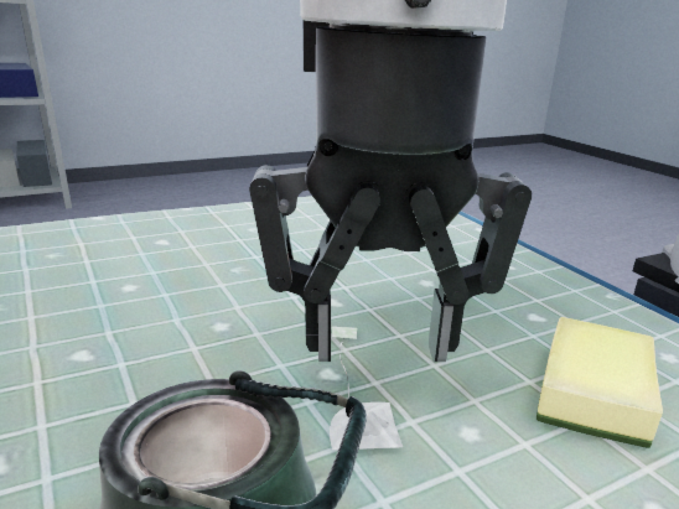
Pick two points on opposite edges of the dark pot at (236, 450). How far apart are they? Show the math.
Physical size ≈ 9.4 cm
Opposite edges: (100, 474), (340, 499)
Size in the image = √((340 − 100)² + (499 − 474)²) = 241 px
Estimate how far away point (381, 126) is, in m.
0.235
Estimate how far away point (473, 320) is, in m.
0.481
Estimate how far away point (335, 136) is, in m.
0.248
